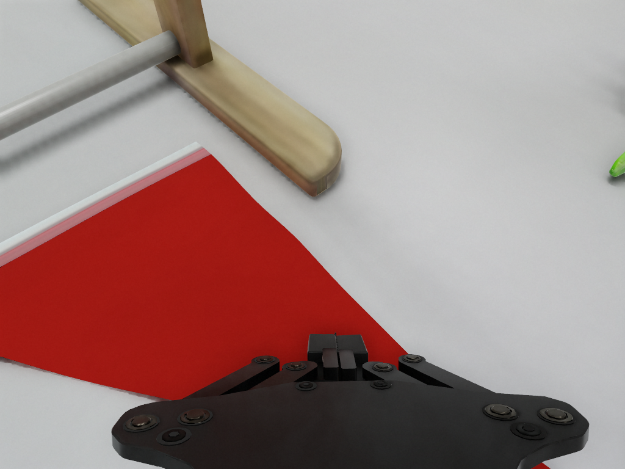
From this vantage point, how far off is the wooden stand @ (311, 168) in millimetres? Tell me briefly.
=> Seen from the camera, the wooden stand @ (311, 168) lies at a depth of 213 millimetres.
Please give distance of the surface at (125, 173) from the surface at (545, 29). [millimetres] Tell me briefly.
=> The distance of the surface at (125, 173) from the surface at (545, 29) is about 242 millimetres.
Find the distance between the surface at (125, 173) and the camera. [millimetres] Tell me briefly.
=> Measured from the camera, the surface at (125, 173) is 228 millimetres away.
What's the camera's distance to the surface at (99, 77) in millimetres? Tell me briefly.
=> Looking through the camera, the surface at (99, 77) is about 236 millimetres away.
